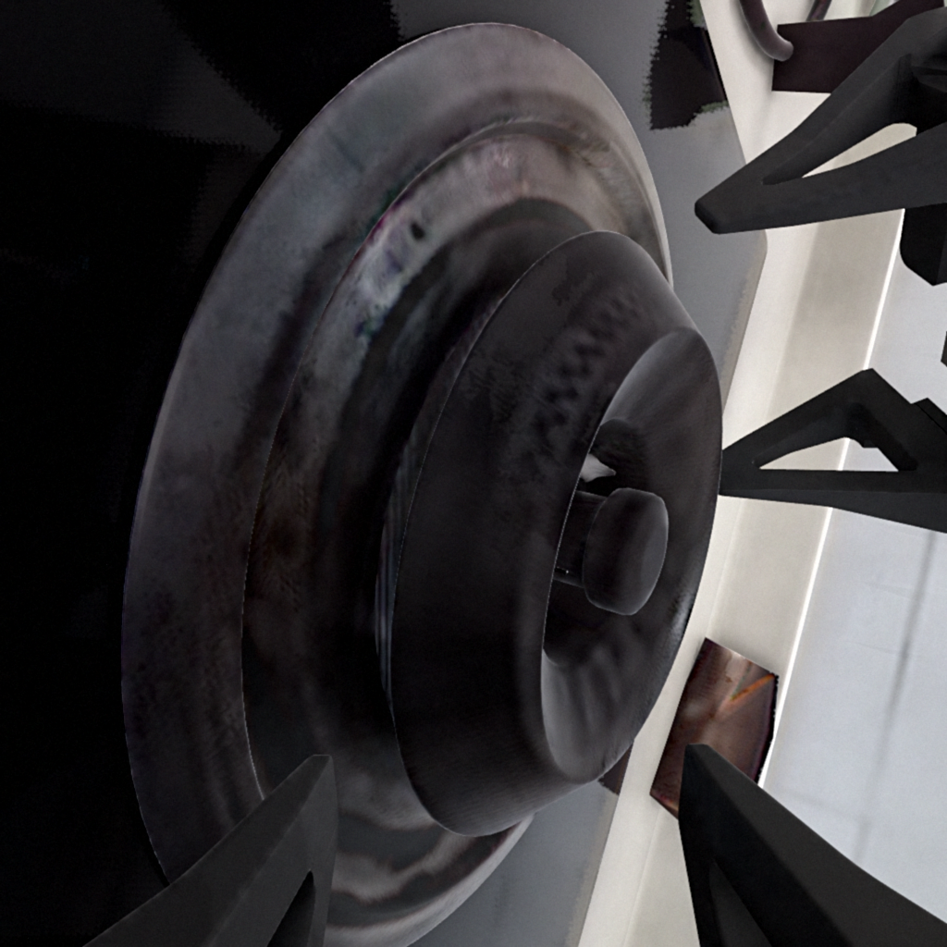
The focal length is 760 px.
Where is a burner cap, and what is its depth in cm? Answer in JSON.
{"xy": [485, 620], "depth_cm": 12.7}
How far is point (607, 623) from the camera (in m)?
0.197
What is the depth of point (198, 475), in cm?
10.4
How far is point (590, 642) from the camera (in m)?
0.192
